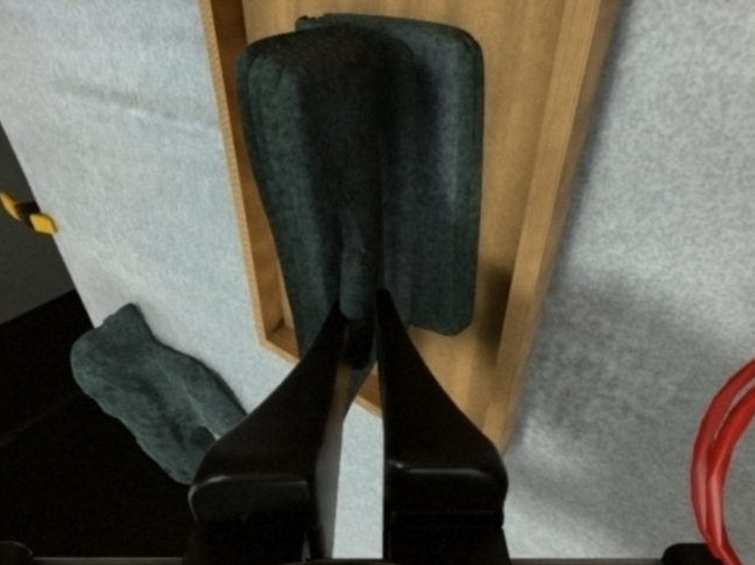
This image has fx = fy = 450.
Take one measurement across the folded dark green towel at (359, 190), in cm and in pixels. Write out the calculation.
Real size ≈ 15.2 cm
Edge pixels: (359, 14), (359, 389)
Size in pixels = 389 − 14 = 375 px
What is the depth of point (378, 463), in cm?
32.2
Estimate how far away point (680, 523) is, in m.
0.191
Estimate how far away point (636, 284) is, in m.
0.160
